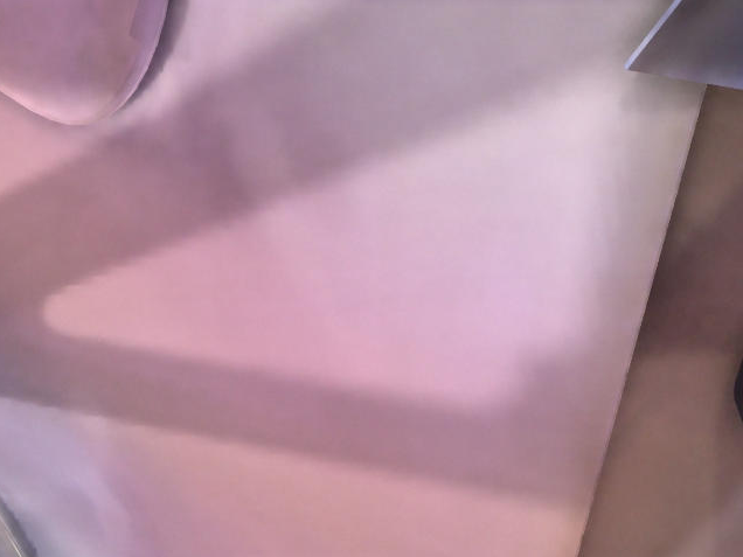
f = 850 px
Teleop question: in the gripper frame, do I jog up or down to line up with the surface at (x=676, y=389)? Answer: Down
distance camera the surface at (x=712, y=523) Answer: 11.6 cm
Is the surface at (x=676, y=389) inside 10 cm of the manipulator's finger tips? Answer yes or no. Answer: Yes
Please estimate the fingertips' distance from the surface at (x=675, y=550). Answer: 6.6 cm
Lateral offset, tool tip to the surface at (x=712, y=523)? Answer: Right 5.6 cm
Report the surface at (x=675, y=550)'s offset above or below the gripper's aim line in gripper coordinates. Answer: Down 4.0 cm
